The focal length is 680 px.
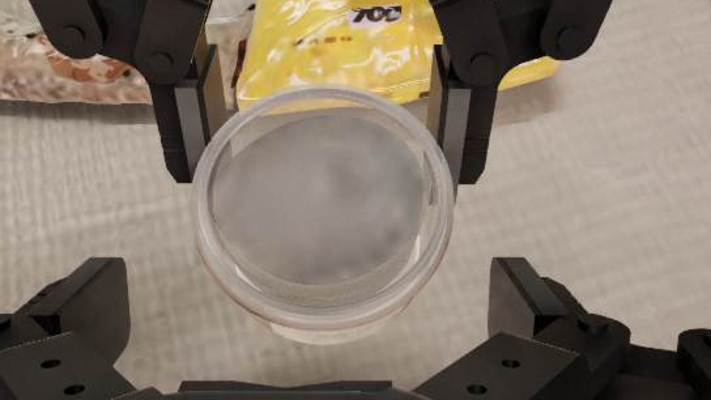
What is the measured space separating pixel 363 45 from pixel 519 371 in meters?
0.31

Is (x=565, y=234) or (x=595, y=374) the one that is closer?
(x=595, y=374)

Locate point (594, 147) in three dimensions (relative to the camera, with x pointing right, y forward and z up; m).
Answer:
(0.139, 0.400, 0.031)

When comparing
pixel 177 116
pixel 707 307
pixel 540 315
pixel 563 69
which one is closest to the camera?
pixel 540 315

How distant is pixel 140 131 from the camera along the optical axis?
1.327 ft

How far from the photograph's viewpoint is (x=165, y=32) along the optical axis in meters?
0.15

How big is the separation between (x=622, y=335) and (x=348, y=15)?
0.994 ft

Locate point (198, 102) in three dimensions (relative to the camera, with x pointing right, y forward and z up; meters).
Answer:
(-0.037, 0.159, 0.023)

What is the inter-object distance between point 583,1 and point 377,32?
249mm

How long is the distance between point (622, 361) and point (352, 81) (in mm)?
294

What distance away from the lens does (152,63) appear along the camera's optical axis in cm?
14.9

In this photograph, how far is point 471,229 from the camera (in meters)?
0.38

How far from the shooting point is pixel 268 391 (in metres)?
0.10

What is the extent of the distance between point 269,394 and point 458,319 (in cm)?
27.1

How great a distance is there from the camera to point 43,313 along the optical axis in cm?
12.3

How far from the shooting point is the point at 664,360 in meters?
0.12

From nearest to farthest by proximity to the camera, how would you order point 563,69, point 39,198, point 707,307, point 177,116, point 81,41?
point 81,41 → point 177,116 → point 707,307 → point 39,198 → point 563,69

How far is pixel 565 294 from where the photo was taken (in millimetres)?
144

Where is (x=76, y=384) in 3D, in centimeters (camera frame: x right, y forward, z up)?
(-3.5, 8.5, -2.3)

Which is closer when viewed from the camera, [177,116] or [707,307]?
[177,116]

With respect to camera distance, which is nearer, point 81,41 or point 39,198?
point 81,41

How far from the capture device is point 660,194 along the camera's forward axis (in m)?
0.39

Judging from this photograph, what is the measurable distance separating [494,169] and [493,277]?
244 mm
